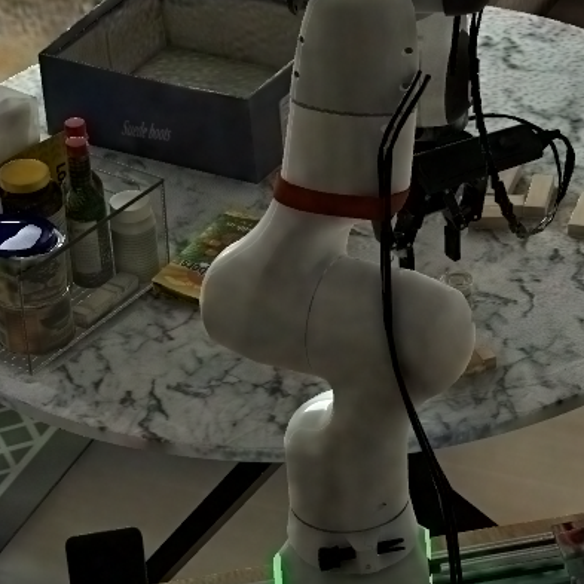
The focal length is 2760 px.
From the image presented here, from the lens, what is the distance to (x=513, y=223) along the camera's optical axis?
2739 mm

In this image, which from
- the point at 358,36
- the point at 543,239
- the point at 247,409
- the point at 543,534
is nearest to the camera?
the point at 358,36

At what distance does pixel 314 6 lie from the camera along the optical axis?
2.339 m

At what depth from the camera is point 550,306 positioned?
305.9 cm

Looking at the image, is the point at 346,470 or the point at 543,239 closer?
the point at 346,470

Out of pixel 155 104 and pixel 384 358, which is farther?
pixel 155 104

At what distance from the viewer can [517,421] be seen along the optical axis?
2.891m

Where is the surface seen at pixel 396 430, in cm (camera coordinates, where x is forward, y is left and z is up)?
(243.7, -9.2, -12.2)

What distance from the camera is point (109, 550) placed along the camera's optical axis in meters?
2.546

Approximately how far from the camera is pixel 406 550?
2.506m

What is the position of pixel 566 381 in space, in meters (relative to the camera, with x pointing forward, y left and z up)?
(2.935, -0.292, -0.095)

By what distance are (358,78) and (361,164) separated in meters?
0.074

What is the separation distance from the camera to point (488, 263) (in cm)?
314.2

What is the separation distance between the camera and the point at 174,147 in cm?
336.0

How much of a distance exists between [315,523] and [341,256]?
0.252m

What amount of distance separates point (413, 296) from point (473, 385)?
1.944ft

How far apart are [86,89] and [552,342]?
72.5cm

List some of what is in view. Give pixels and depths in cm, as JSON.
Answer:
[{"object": "wooden block", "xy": [541, 192], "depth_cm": 323.9}, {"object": "blue lid", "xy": [28, 238], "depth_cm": 299.2}]
